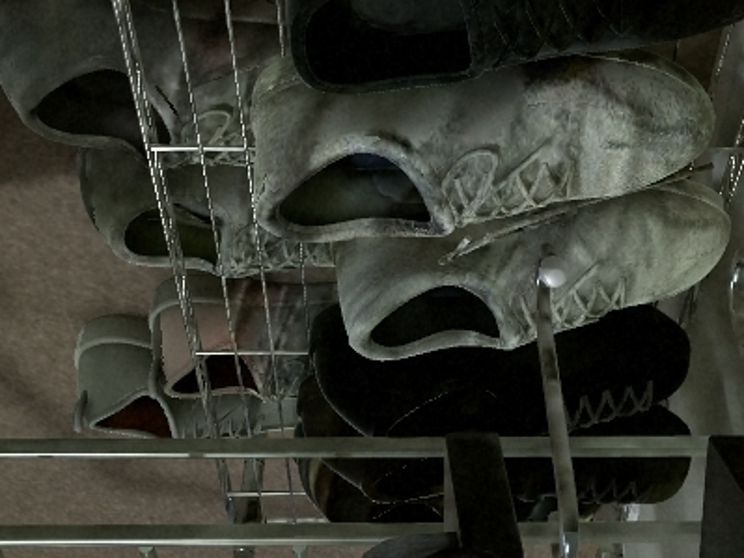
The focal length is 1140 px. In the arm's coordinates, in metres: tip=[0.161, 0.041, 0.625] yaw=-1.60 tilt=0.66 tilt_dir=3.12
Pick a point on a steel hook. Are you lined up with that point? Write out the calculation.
Steel hook: pixel (549, 271)
Spot straight below the gripper: above the picture
Error right in the picture ≈ 0.003 m
Error up in the picture ≈ -0.035 m
Picture right, in the arm's axes = (cos(yaw), sin(yaw)) = (cos(-1.60), sin(-1.60)) = (-0.029, -1.000)
Picture up, in the arm's axes = (-sin(yaw), cos(yaw)) = (1.000, -0.029)
Move = error right × picture right + error up × picture up = 0.003 × (-0.029, -1.000) + (-0.035) × (1.000, -0.029) = (-0.035, -0.002) m
Goal = tip + move = (0.161, 0.041) + (-0.035, -0.002) = (0.126, 0.039) m
Length of the move = √((-0.035)² + (-0.002)²) = 0.035 m
Lined up (within 0.02 m)? 0.035 ≥ 0.02, so no
